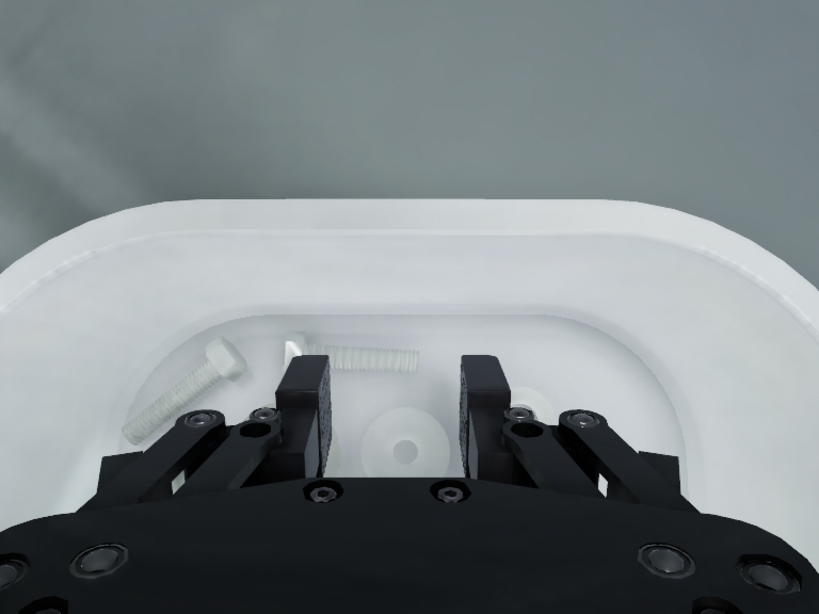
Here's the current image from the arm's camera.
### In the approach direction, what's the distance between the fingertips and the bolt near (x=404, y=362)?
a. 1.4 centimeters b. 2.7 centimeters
b. 2.7 centimeters

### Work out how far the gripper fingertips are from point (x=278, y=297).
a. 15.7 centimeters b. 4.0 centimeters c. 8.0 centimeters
b. 4.0 centimeters

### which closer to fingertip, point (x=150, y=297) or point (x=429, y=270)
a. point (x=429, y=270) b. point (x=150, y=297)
a. point (x=429, y=270)

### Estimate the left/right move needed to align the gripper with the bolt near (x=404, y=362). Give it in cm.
right 0.2 centimeters

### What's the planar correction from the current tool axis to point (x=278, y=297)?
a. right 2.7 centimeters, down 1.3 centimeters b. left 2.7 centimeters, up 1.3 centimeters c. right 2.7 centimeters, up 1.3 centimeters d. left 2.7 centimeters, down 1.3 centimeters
b. left 2.7 centimeters, up 1.3 centimeters

